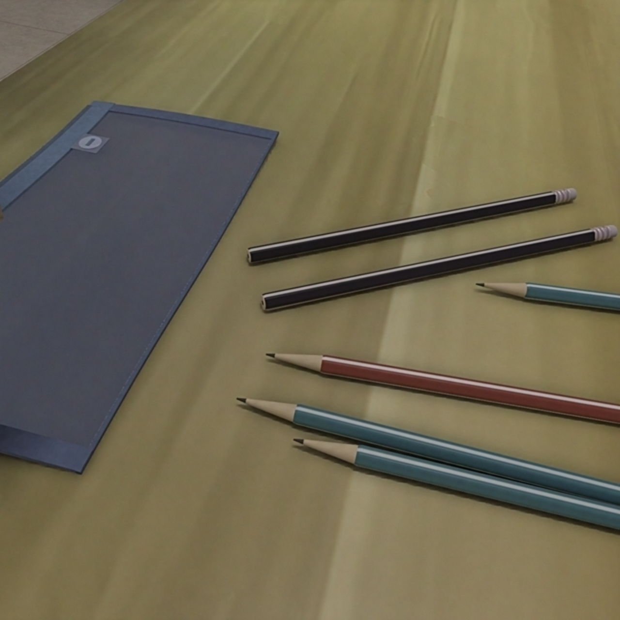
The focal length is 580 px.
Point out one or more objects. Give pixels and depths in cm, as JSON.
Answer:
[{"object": "blue pen pouch", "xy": [105, 271], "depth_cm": 25.4}, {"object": "black pencil", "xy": [409, 227], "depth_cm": 28.8}, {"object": "teal pencil", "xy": [613, 302], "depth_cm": 25.9}]

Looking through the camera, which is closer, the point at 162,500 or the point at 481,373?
the point at 162,500

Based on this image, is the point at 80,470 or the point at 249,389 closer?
the point at 80,470

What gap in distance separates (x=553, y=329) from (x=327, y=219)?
11.8cm

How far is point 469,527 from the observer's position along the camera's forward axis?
18.7cm

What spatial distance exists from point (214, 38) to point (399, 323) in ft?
1.009

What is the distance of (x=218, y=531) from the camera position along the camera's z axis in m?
0.180

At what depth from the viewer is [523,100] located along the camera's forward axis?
16.07 inches

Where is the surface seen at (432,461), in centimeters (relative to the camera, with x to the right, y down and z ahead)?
(4.2, 5.3, 20.3)

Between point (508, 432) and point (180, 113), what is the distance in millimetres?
259

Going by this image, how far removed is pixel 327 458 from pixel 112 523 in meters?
0.072

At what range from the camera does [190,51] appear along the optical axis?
1.389ft

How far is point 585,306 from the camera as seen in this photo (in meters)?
0.264

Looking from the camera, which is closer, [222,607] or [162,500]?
[222,607]

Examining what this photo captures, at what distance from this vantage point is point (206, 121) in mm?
343

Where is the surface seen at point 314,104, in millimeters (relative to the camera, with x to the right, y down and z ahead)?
(3, -134, 380)

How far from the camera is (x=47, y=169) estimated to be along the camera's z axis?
0.302 m

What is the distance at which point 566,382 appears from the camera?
0.762ft
